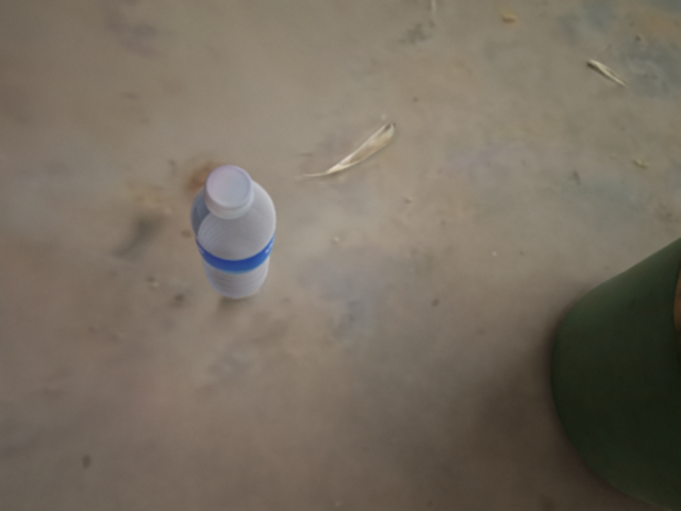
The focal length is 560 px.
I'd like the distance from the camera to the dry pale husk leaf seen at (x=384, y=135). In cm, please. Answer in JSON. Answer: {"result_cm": 64.3}
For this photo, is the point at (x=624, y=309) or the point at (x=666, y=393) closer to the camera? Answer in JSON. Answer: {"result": "point at (x=666, y=393)"}
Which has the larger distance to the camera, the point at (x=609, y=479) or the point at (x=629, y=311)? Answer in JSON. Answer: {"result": "point at (x=609, y=479)"}
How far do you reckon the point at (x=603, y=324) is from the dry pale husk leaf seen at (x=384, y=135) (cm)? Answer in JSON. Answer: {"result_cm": 30.6}
